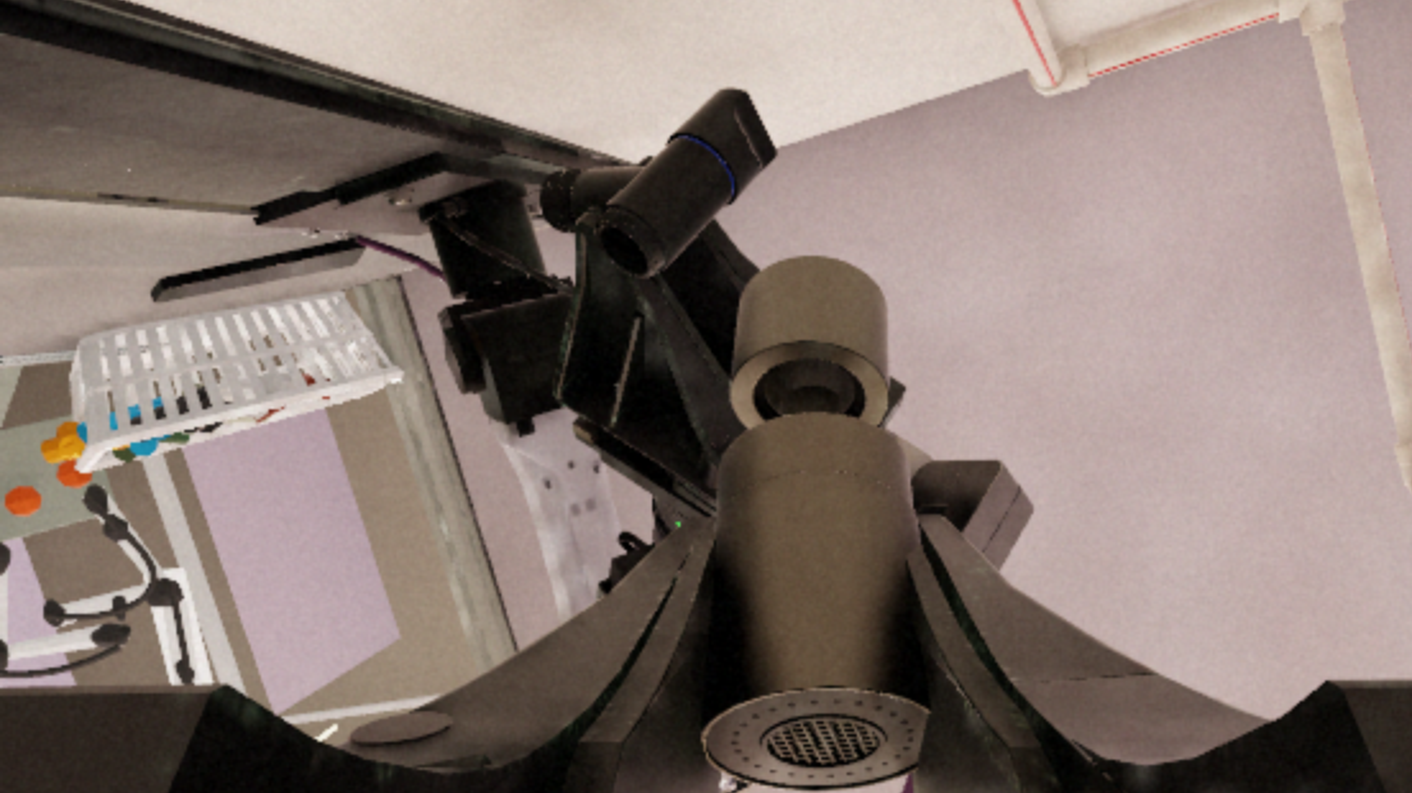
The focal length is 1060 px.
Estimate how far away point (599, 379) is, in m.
0.37
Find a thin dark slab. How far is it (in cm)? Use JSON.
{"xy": [315, 254], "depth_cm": 74.1}
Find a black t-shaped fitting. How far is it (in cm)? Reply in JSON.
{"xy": [676, 177], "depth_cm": 30.2}
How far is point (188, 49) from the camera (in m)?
0.40
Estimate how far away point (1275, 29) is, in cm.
87.9
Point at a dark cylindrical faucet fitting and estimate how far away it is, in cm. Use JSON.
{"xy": [814, 520], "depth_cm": 12.6}
